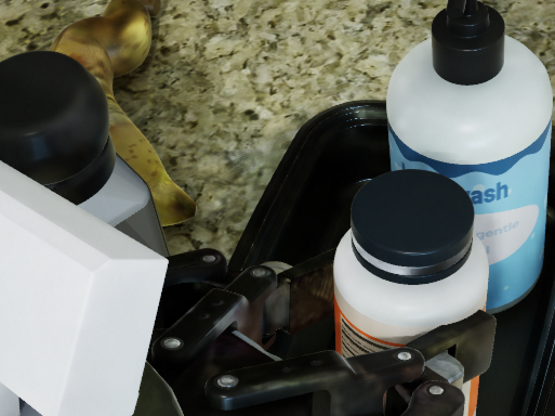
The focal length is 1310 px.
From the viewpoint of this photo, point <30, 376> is two hundred seventy-one millimetres away.
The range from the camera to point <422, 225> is four hundred six millimetres.
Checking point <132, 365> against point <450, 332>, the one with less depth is point <132, 365>.
